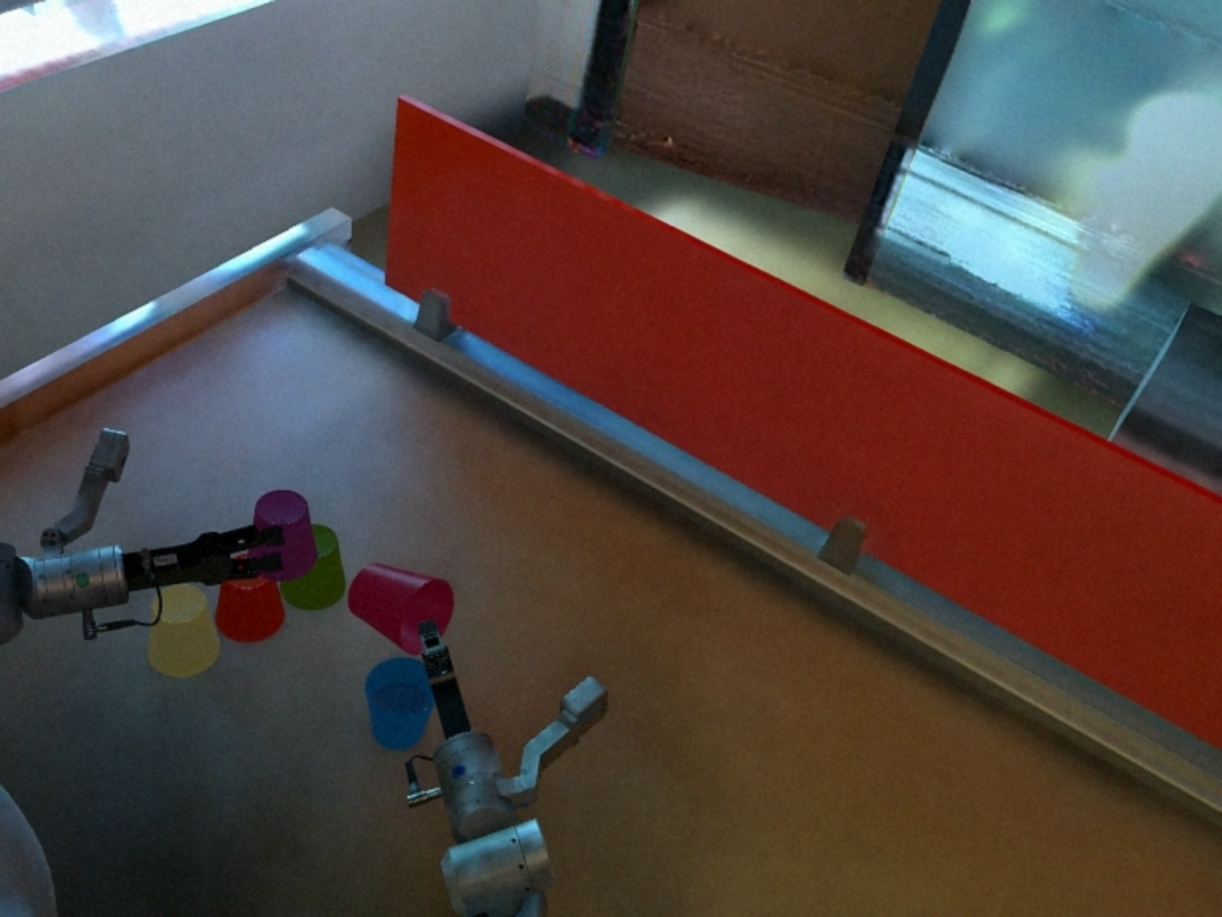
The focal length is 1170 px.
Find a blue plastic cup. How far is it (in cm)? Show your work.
Position in the image: (395, 688)
Edges: (393, 657), (409, 748)
Size in pixels = sqrt((409 - 393)**2 + (748 - 657)**2) = 92 px
Actual size ~ 10.0 cm
Depth = focal length * actual size / size in pixels = 1170 * 10.0 / 92 = 127.2 cm
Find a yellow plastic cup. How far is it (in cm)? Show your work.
Position in the image: (188, 636)
Edges: (164, 589), (191, 674)
Size in pixels = sqrt((191 - 164)**2 + (674 - 589)**2) = 89 px
Actual size ~ 10.1 cm
Depth = focal length * actual size / size in pixels = 1170 * 10.1 / 89 = 132.8 cm
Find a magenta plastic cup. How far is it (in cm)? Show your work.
Position in the image: (395, 618)
Edges: (348, 597), (449, 622)
Size in pixels = sqrt((449 - 348)**2 + (622 - 597)**2) = 104 px
Actual size ~ 10.2 cm
Depth = focal length * actual size / size in pixels = 1170 * 10.2 / 104 = 114.8 cm
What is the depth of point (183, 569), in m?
1.126
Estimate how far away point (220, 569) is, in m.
1.154
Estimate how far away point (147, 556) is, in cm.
109.2
